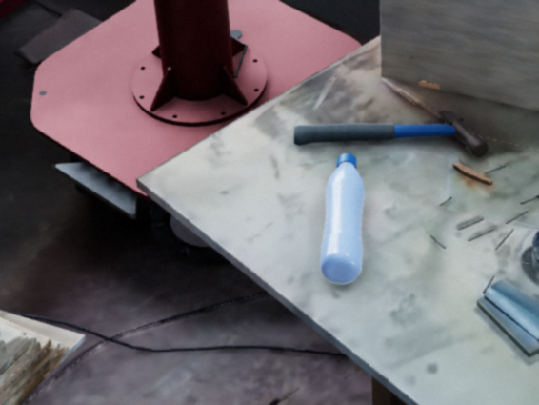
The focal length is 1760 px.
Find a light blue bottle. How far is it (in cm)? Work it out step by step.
Position in the image: (342, 271)
Endpoints: (324, 222), (361, 224)
Apparent size = sqrt((361 - 324)^2 + (224 - 222)^2) = 37 px
Physical size: about 5.2 cm
Depth = focal length * physical size / apparent size = 1760 * 5.2 / 37 = 247.4 cm
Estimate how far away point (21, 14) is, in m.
3.857
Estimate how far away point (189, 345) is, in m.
3.093
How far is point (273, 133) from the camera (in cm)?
268.9
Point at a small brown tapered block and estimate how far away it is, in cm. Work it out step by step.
Position in the image: (469, 173)
Endpoints: (453, 164), (491, 185)
Apparent size = sqrt((491 - 453)^2 + (185 - 164)^2) = 43 px
Physical size: about 6.8 cm
Depth = focal length * physical size / apparent size = 1760 * 6.8 / 43 = 278.3 cm
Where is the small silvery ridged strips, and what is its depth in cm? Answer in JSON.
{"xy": [515, 316], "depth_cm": 235.5}
